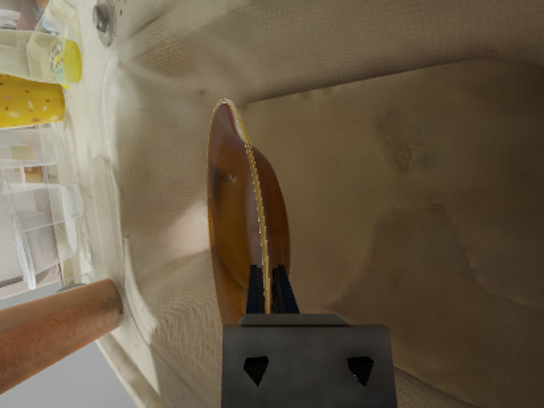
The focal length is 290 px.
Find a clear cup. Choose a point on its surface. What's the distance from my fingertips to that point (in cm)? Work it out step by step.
Where the fingertips would meet: at (267, 289), depth ≈ 15.5 cm
Clear cup: at (9, 216), depth ≈ 40.6 cm
Ahead = object depth - fingertip depth = 40.6 - 15.5 = 25.1 cm
Right of the fingertips ≈ -34.7 cm
Down from the fingertips ≈ 0.0 cm
Distance = sqrt(ahead^2 + right^2 + down^2) = sqrt(25.1^2 + (-34.7)^2 + 0.0^2) = 42.8 cm
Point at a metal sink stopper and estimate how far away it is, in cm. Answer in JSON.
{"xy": [103, 25], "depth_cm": 29.1}
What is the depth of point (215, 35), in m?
0.206
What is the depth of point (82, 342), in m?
0.359
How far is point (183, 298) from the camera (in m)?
0.373
